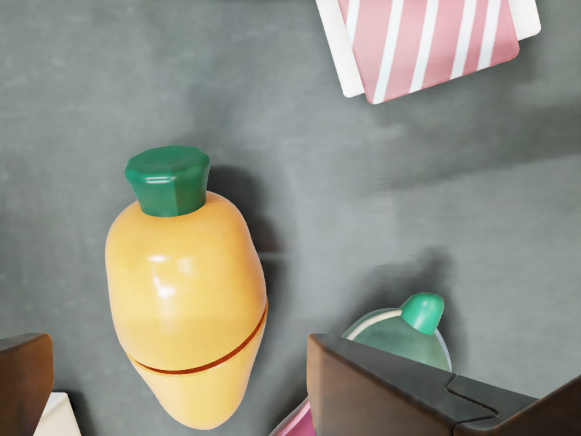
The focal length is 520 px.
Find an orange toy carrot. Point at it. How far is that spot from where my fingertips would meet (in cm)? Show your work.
Where the fingertips would meet: pixel (179, 364), depth ≈ 9.5 cm
Orange toy carrot: pixel (165, 309), depth ≈ 11.4 cm
Ahead = object depth − fingertip depth = 11.4 − 9.5 = 1.9 cm
Right of the fingertips ≈ -0.5 cm
Down from the fingertips ≈ -0.7 cm
Straight-line distance = √(ahead² + right² + down²) = √(1.9² + (-0.5)² + (-0.7)²) = 2.1 cm
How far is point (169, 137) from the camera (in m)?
0.147
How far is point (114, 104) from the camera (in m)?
0.151
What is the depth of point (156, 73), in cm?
14.3
